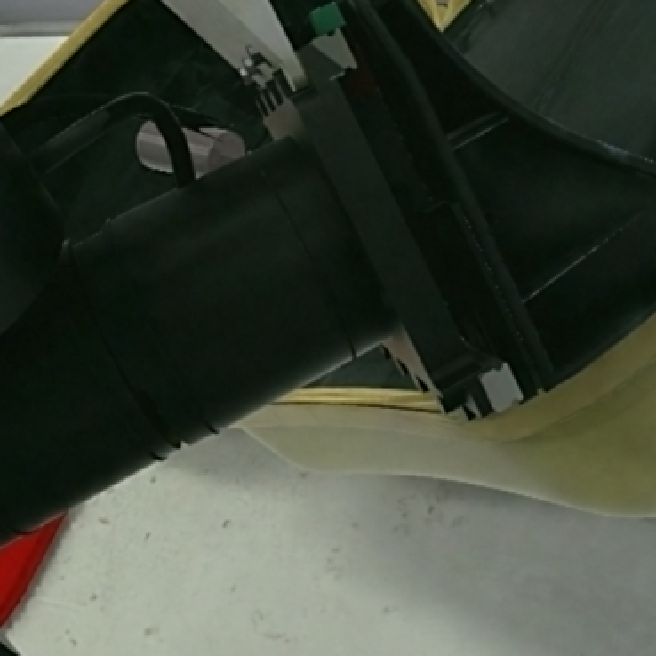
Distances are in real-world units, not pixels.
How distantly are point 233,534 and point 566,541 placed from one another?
0.231 metres

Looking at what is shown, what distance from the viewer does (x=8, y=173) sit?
0.538ft

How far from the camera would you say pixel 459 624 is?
552mm

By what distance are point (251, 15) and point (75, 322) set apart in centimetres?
7.3

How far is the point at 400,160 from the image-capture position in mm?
190

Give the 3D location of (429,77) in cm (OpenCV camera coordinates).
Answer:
(2.4, -6.0, 20.1)

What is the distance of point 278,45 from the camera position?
0.175m

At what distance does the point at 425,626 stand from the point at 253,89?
1.778 feet

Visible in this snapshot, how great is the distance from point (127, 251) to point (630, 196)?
4.90 inches

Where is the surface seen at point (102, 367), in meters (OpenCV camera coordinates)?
(-0.046, 0.007, 0.188)

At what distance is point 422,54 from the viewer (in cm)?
19.4

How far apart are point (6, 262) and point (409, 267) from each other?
78 millimetres

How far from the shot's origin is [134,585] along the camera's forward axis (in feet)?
2.145

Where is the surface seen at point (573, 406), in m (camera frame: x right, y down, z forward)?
(0.070, 0.022, 0.247)

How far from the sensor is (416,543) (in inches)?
23.18

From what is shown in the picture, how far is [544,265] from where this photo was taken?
0.208 meters

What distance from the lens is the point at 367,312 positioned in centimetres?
19.8
